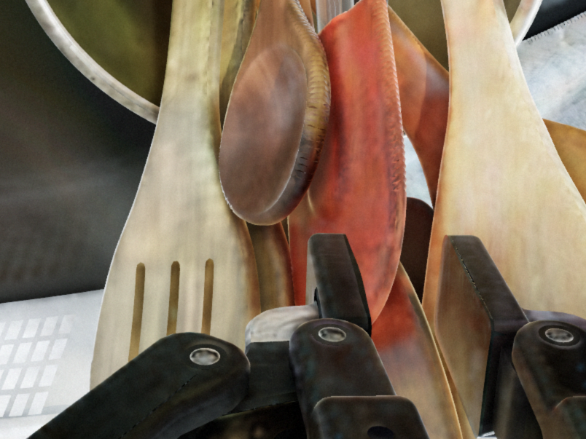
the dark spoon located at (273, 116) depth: 0.247 m
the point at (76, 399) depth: 0.536 m
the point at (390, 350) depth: 0.218 m
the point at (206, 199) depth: 0.250 m
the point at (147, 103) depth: 0.272 m
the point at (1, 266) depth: 0.593 m
